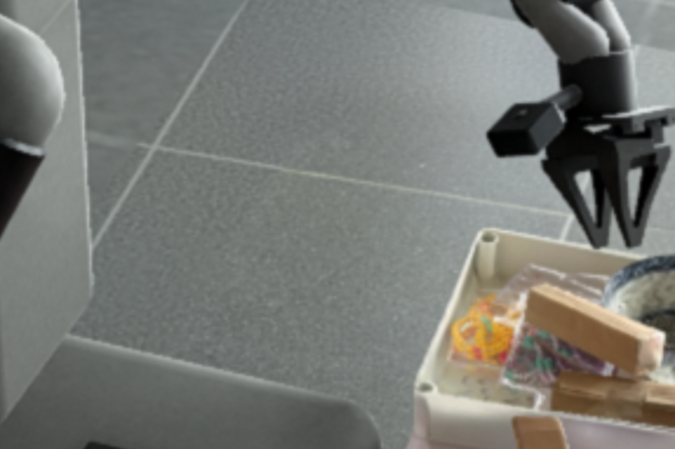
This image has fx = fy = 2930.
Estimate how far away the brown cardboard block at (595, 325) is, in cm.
210.2
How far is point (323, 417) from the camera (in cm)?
215.5
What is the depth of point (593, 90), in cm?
216.9
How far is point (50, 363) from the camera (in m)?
2.193
